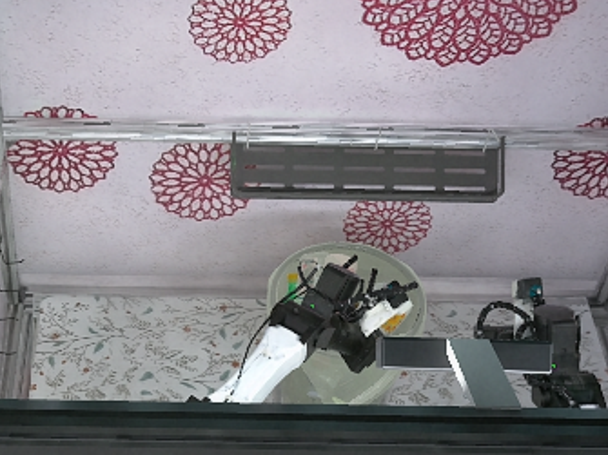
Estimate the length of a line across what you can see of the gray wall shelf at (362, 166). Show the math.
Real size ~ 48.9 cm
Edge pixels: (230, 164), (504, 170)
Size in the image = sqrt((504 - 230)**2 + (170 - 164)**2) = 274 px
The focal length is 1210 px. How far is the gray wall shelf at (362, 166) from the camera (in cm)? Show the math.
Distance from the camera = focal length * real size / size in the image = 1210 * 48.9 / 274 = 215.9 cm
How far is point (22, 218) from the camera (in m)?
2.364
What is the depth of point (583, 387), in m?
1.678
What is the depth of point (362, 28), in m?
2.015
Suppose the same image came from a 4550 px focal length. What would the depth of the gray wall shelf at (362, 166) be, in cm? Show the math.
Distance from the camera = focal length * real size / size in the image = 4550 * 48.9 / 274 = 812.0 cm
